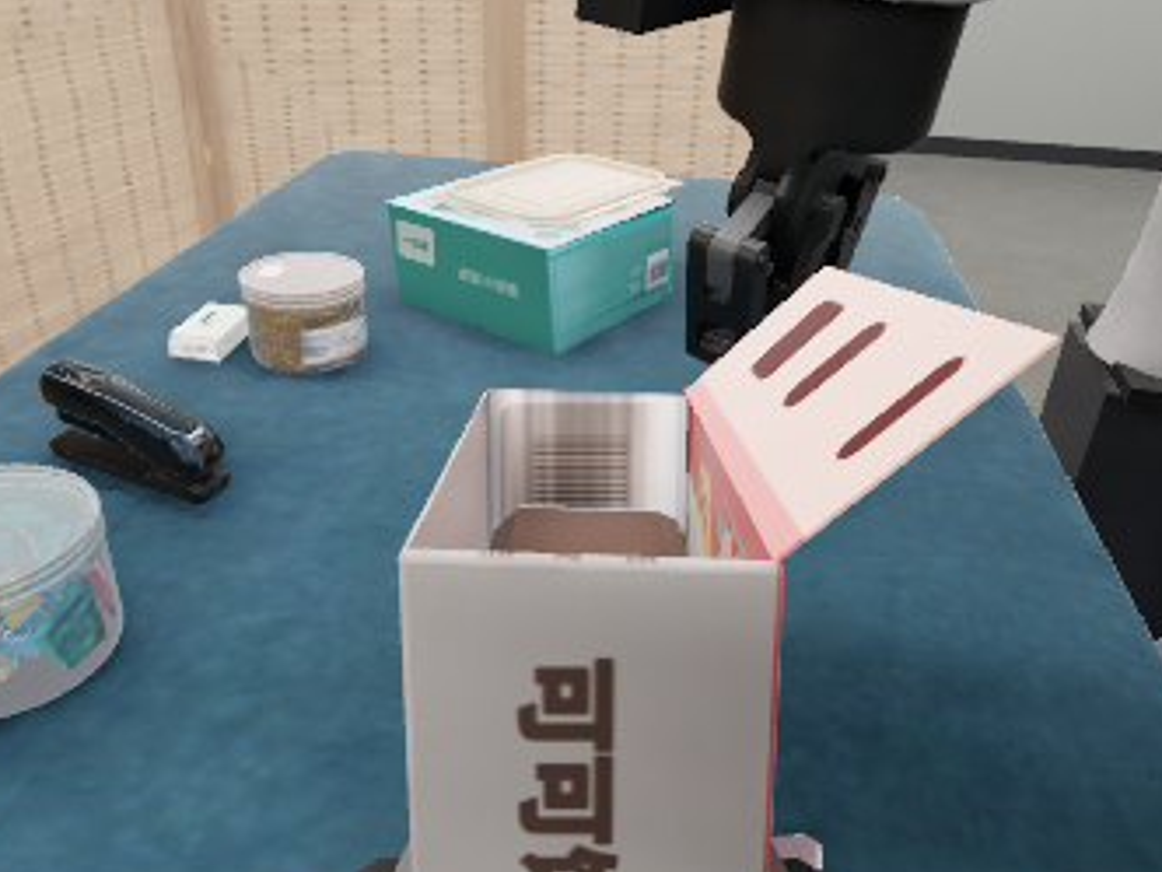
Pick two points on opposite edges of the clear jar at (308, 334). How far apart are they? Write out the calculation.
Real size ~ 8.1 cm
Endpoints: (248, 338), (366, 331)
Apparent size = sqrt((366 - 248)**2 + (338 - 331)**2) = 118 px
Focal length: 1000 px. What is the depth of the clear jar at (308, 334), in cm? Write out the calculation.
Depth = focal length * real size / apparent size = 1000 * 8.1 / 118 = 68.6 cm
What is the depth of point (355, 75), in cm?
147.7
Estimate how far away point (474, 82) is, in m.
1.52
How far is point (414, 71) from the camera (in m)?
1.49
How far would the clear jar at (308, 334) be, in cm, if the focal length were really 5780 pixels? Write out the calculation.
Depth = focal length * real size / apparent size = 5780 * 8.1 / 118 = 396.8 cm
